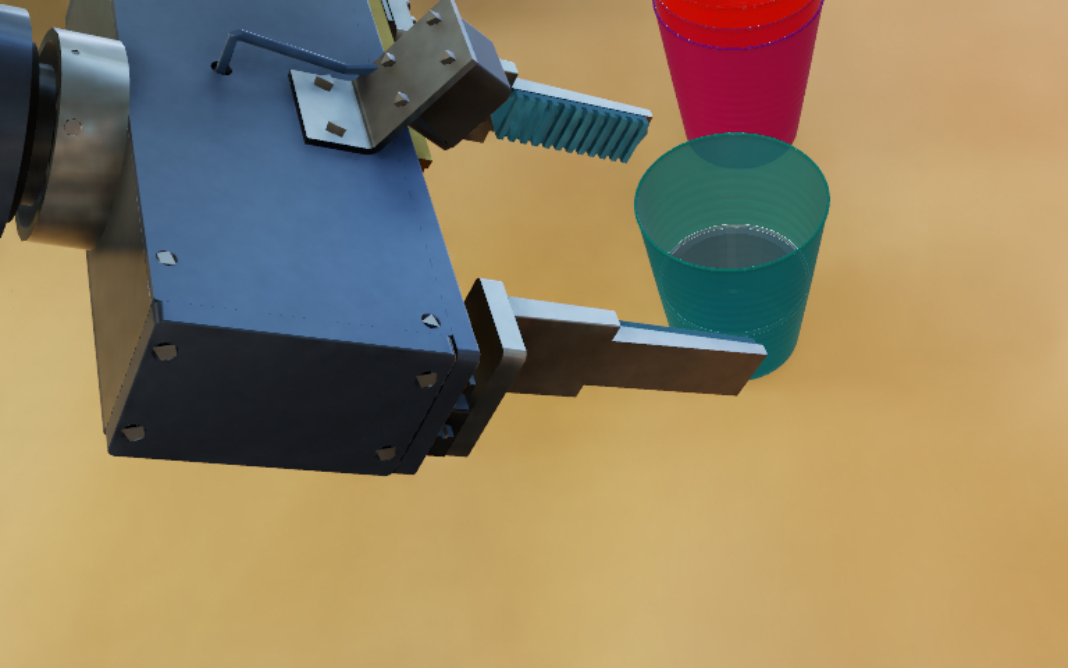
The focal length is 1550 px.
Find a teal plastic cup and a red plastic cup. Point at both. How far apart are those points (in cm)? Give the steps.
Teal plastic cup: pixel (757, 199), depth ≈ 63.6 cm
Red plastic cup: pixel (700, 34), depth ≈ 65.1 cm
Offset across the image ≈ 7.4 cm
Depth offset = 65.1 - 63.6 = 1.5 cm
Straight-line distance = sqrt(offset across the image^2 + depth offset^2) = sqrt(7.4^2 + 1.5^2) = 7.6 cm
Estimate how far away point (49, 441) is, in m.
0.665
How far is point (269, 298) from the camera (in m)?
0.328
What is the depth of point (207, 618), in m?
0.597
